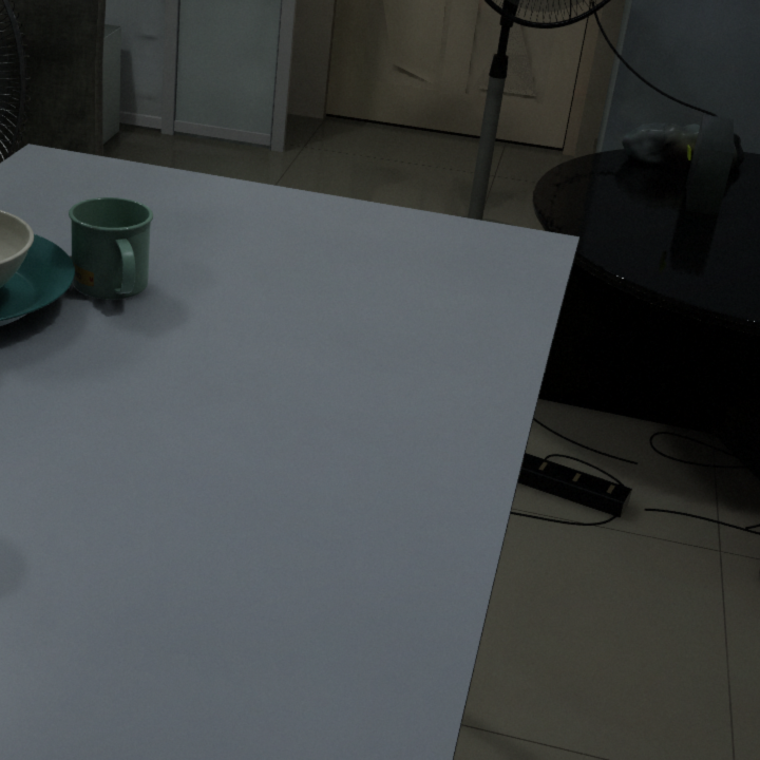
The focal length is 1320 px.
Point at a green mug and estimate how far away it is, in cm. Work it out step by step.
Pixel: (119, 224)
Opposite edges: (72, 248), (149, 248)
Span in the image = 149 − 72 = 77 px
Real span ≈ 8.1 cm
Distance from the camera = focal length × real span ÷ span in the image = 1320 × 8.1 ÷ 77 = 138.9 cm
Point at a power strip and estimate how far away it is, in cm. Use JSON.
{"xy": [555, 482], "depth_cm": 246.9}
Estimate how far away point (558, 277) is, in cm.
151.7
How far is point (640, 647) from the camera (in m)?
2.12
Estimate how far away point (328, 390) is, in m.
1.25
